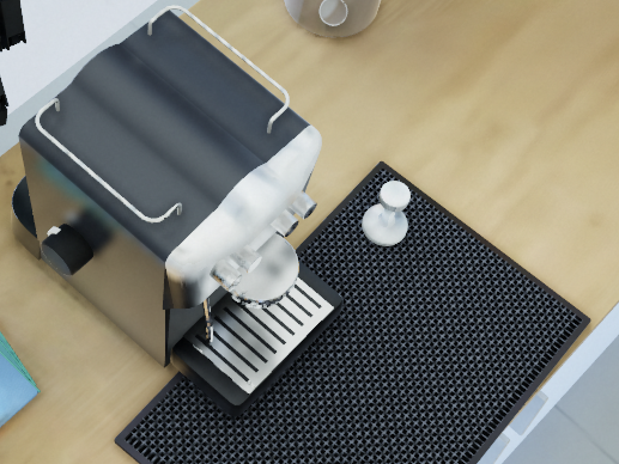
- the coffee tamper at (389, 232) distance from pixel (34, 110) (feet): 4
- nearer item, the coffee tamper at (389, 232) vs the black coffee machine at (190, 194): black coffee machine
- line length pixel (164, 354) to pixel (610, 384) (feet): 4
